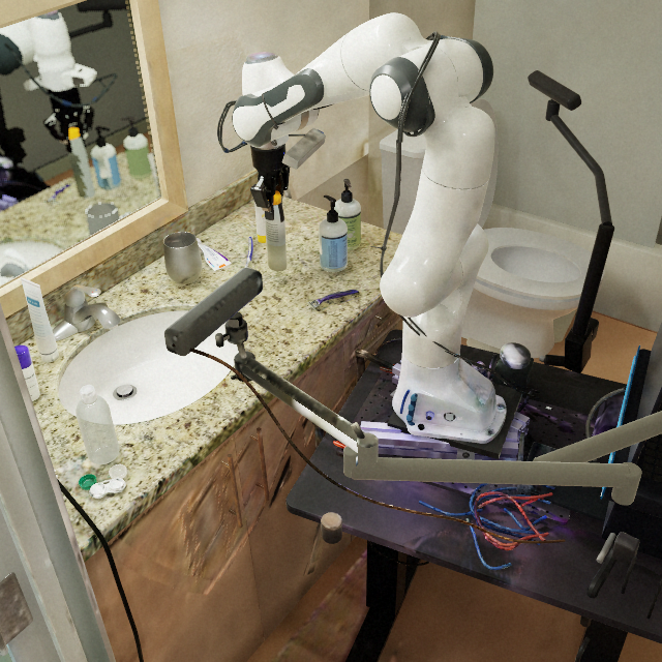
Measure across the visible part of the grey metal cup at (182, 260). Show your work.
Physical size ≈ 12.7 cm
Endpoints: (180, 231), (185, 284)
Size in the image = sqrt((185 - 180)^2 + (284 - 231)^2) = 53 px
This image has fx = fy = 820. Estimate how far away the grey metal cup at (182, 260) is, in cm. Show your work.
Depth = focal length * physical size / size in the image = 820 * 12.7 / 53 = 196.5 cm
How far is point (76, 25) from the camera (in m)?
1.667
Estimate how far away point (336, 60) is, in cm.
138.2
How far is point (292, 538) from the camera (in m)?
2.023
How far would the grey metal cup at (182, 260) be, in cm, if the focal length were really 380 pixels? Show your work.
Depth = focal length * physical size / size in the image = 380 * 12.7 / 53 = 91.1 cm
